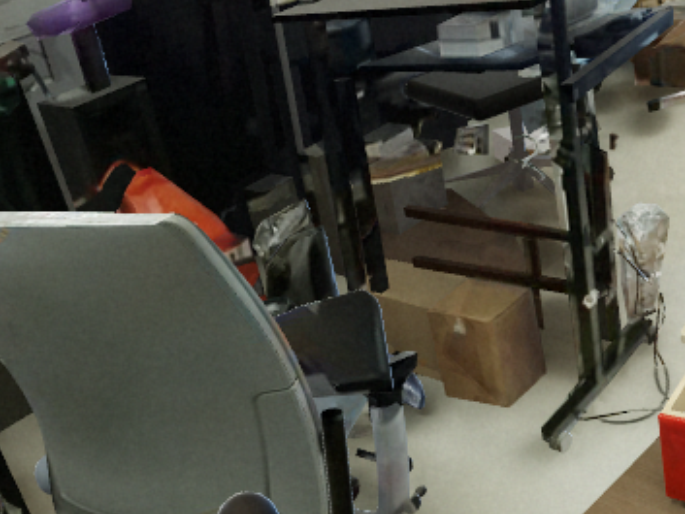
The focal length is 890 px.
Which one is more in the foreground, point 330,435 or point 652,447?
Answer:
point 330,435
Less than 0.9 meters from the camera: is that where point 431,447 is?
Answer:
no
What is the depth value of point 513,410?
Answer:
2.05 meters
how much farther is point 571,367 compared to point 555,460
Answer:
0.29 meters
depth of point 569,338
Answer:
2.27 meters
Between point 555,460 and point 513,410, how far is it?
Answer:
0.20 meters
